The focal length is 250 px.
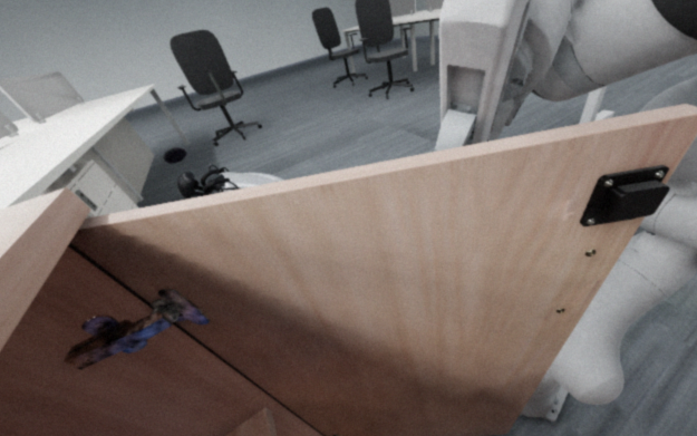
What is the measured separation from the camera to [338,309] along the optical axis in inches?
10.56

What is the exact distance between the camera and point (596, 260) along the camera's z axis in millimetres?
211

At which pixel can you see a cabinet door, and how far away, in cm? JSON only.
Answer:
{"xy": [350, 293], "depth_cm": 25.0}

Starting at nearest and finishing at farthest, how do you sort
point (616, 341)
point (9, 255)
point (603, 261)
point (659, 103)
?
point (9, 255) < point (603, 261) < point (659, 103) < point (616, 341)

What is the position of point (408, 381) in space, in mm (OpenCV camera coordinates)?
(99, 261, 397)

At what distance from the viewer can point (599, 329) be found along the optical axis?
42.7 centimetres

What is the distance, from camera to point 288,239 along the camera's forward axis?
0.674ft

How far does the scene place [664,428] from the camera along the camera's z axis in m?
0.57

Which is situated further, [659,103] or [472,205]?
[659,103]

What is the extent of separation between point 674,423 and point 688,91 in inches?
33.59

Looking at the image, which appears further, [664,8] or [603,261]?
[603,261]

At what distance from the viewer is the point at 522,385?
409 mm

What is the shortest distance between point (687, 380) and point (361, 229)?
43.72 inches

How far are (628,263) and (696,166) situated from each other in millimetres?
212

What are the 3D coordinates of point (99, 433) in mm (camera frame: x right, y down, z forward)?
(-273, 240, 313)

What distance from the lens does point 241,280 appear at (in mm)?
240

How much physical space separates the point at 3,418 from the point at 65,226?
219 mm

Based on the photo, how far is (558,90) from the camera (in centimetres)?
25.1
